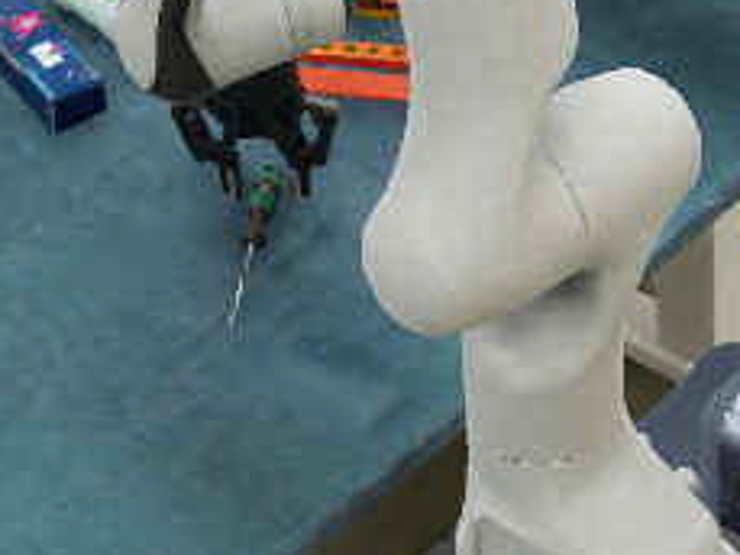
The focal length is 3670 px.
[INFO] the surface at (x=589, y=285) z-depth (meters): 2.46
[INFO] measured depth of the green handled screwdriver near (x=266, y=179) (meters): 2.96
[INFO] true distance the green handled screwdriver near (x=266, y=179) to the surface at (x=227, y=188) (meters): 0.03
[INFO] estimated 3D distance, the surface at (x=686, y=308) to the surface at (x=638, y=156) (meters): 1.35
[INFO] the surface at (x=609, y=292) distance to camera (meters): 2.46
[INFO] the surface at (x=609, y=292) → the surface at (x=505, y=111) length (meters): 0.19
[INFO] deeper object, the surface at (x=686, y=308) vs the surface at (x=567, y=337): surface at (x=686, y=308)
